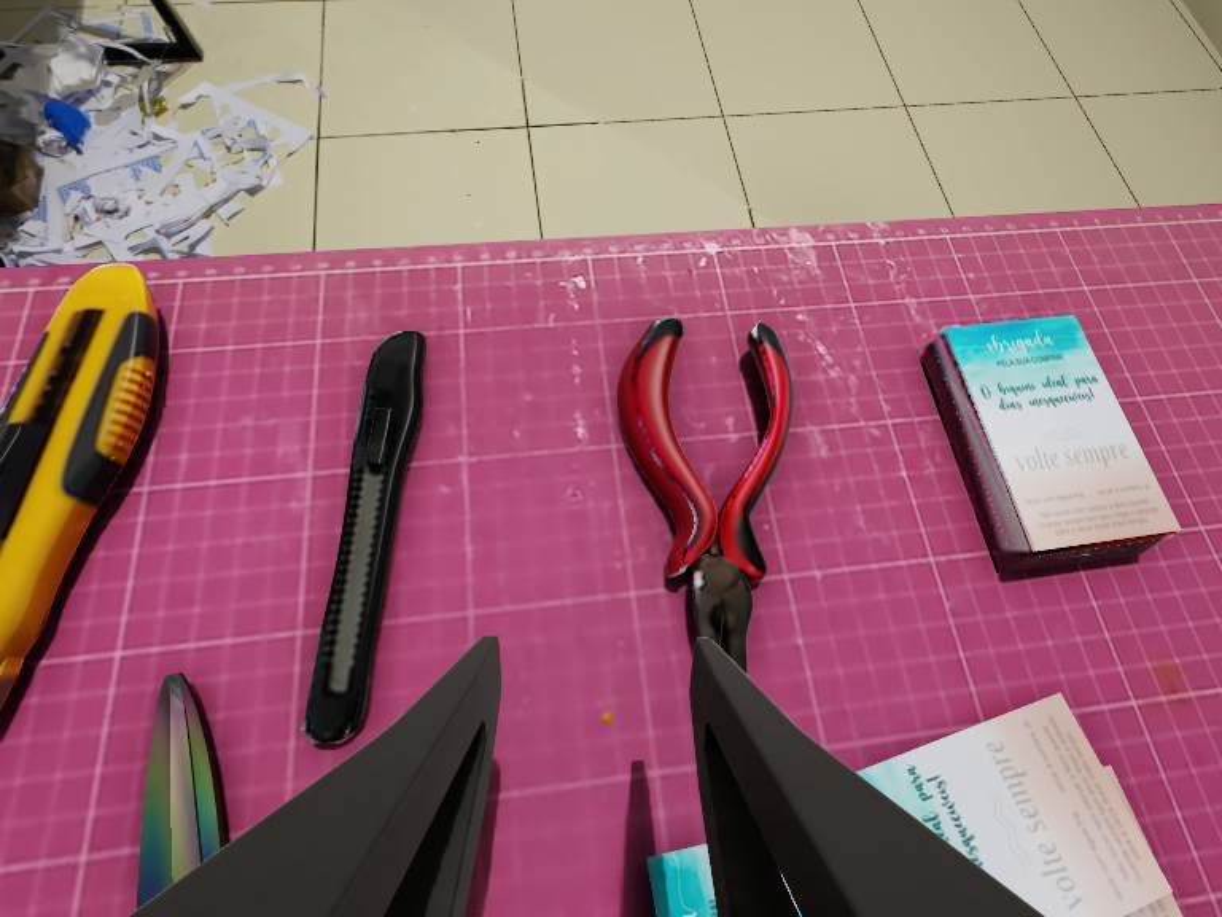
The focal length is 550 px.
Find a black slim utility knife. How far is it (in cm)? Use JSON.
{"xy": [393, 437], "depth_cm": 18.0}
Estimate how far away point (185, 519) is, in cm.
17.4
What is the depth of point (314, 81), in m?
1.290
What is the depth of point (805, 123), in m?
1.331
